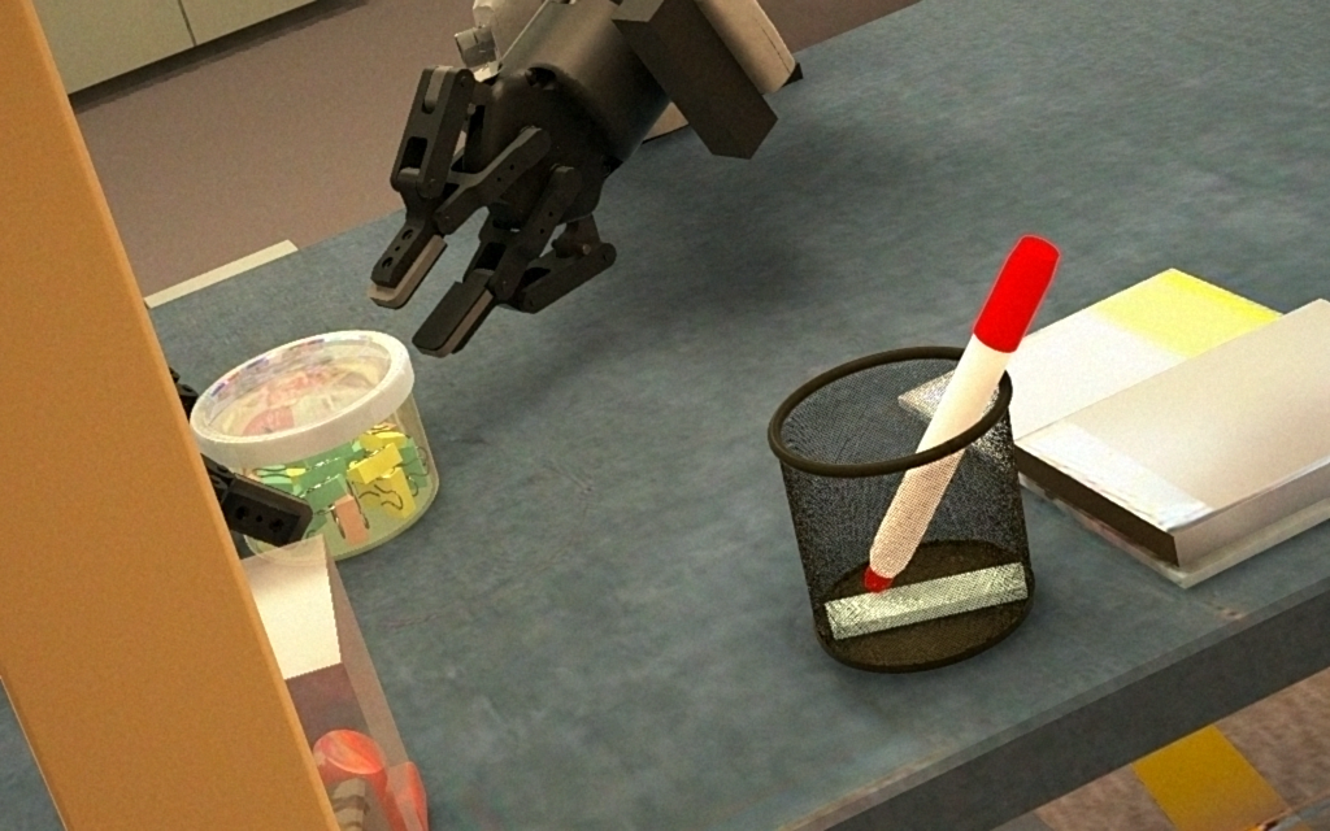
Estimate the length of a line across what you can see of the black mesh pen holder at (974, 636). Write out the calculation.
Actual size ~ 8.3 cm
Edges: (796, 537), (1019, 483)
Size in pixels = sqrt((1019 - 796)**2 + (537 - 483)**2) = 229 px
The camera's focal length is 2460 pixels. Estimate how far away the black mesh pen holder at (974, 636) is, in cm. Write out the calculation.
Distance = focal length * actual size / size in pixels = 2460 * 8.3 / 229 = 89.2 cm
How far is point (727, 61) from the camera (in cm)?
109.9
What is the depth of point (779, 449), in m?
0.85
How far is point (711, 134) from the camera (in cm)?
112.0
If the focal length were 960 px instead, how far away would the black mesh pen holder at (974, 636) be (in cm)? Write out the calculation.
Distance = focal length * actual size / size in pixels = 960 * 8.3 / 229 = 34.8 cm
